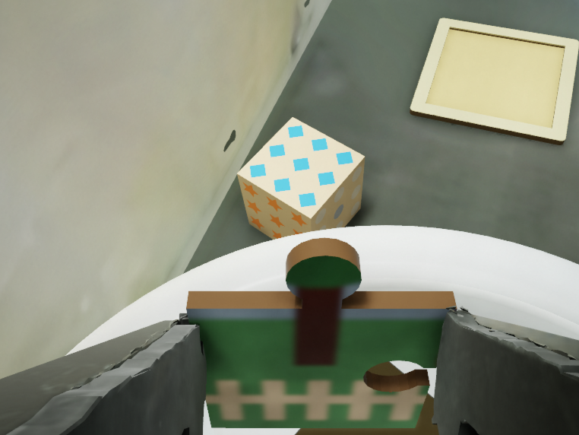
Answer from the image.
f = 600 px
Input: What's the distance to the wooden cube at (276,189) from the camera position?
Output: around 35.2 cm
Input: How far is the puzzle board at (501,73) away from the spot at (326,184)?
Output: around 20.4 cm
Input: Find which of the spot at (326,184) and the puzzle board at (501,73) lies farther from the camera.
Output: the puzzle board at (501,73)
